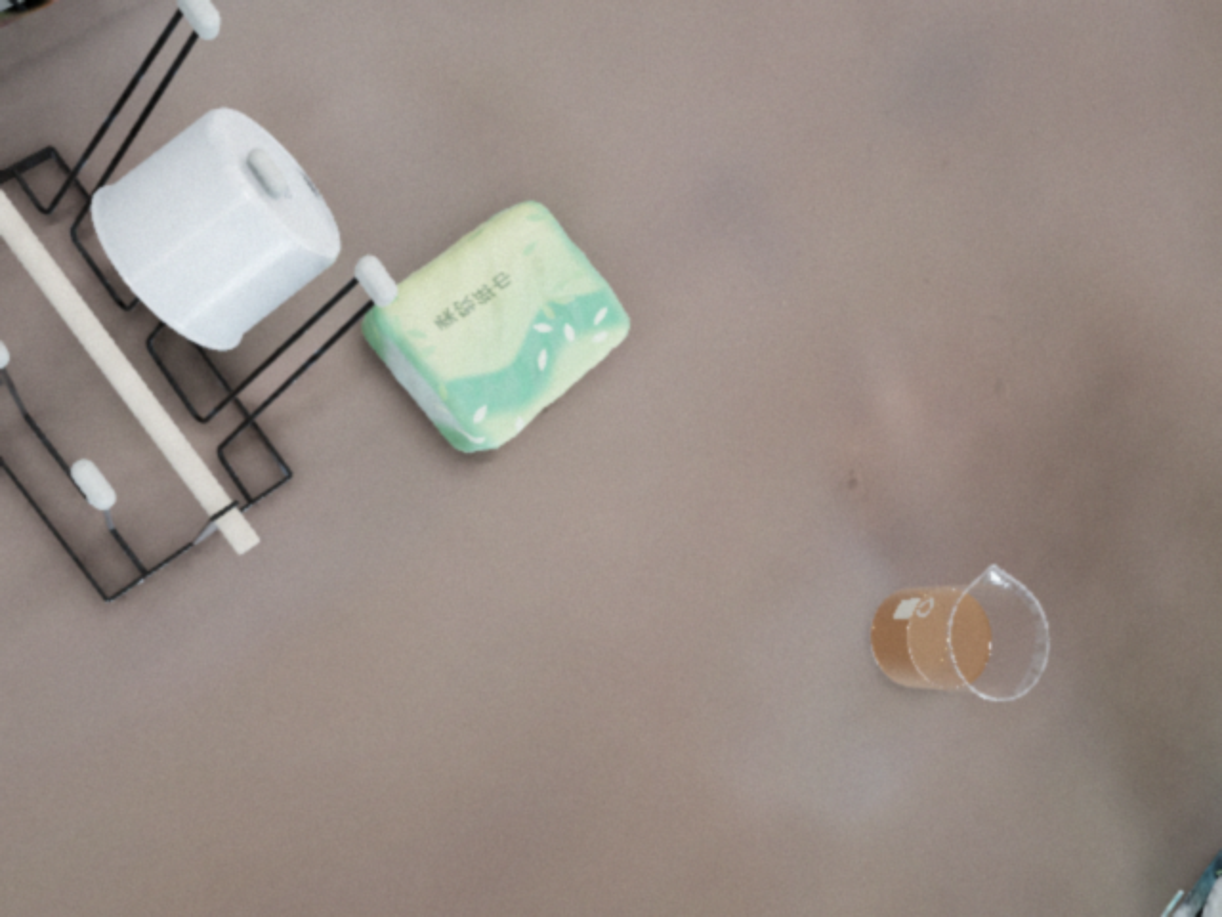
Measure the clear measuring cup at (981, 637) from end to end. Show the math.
True size ~ 11.5 cm
Opposite edges: (878, 665), (1045, 620)
Size in the image = sqrt((1045 - 878)**2 + (665 - 620)**2) = 173 px
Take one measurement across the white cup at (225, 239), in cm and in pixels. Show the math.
True size ~ 8.8 cm
Opposite edges: (152, 153), (280, 304)
Size in the image = sqrt((280 - 152)**2 + (304 - 153)**2) = 198 px
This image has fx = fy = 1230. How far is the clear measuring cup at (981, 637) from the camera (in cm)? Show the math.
Depth = focal length * true size / size in the image = 1230 * 11.5 / 173 = 81.8 cm
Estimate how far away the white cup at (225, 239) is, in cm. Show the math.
Depth = focal length * true size / size in the image = 1230 * 8.8 / 198 = 54.7 cm
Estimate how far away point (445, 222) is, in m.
0.78
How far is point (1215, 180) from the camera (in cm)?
102.8
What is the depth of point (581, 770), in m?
0.77
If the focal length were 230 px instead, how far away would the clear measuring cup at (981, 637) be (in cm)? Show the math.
Depth = focal length * true size / size in the image = 230 * 11.5 / 173 = 15.3 cm
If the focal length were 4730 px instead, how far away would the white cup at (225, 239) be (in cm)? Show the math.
Depth = focal length * true size / size in the image = 4730 * 8.8 / 198 = 210.2 cm
